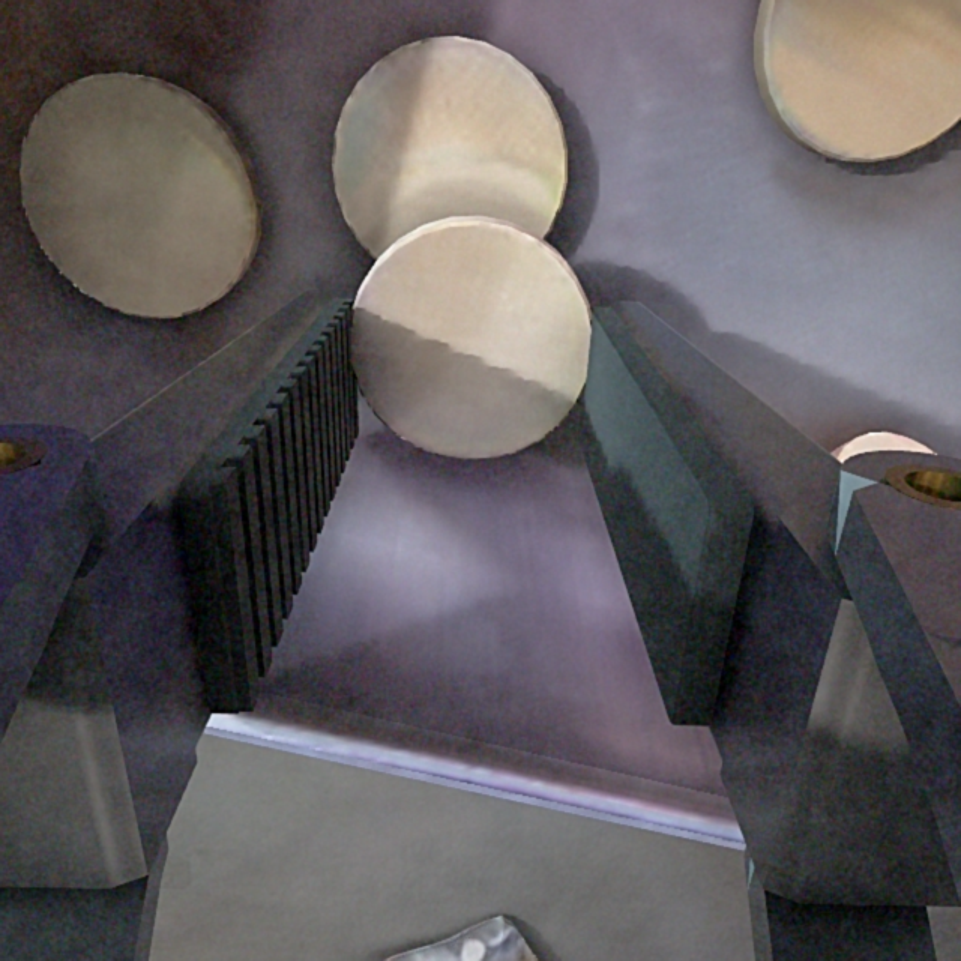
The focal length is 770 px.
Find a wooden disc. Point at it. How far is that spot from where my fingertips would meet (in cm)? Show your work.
Where the fingertips would meet: at (470, 371), depth ≈ 11.3 cm
Wooden disc: at (436, 340), depth ≈ 10.8 cm
Forward = object depth - fingertip depth = 10.8 - 11.3 = -0.5 cm
Right of the fingertips ≈ -0.5 cm
Down from the fingertips ≈ -0.4 cm
Total distance = sqrt(forward^2 + right^2 + down^2) = sqrt((-0.5)^2 + (-0.5)^2 + (-0.4)^2) = 0.8 cm
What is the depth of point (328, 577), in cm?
9.7
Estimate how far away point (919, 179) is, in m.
0.12
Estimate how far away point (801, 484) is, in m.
0.05
